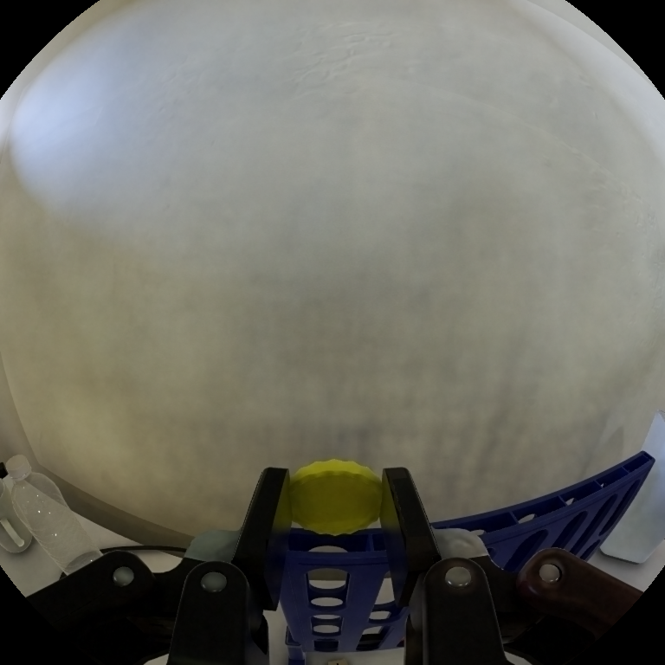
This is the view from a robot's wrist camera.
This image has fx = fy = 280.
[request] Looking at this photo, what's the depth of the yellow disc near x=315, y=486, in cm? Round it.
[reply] Somewhere near 8 cm.
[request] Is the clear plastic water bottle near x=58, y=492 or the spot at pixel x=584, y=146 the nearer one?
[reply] The clear plastic water bottle near x=58, y=492.
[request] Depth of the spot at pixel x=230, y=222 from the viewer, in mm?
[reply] 218 mm, roughly.
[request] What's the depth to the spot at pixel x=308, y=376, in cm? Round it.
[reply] It's roughly 25 cm from the lens.
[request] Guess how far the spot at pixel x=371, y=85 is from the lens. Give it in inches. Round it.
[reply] Around 7 in.
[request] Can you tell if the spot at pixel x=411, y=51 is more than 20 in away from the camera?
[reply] no
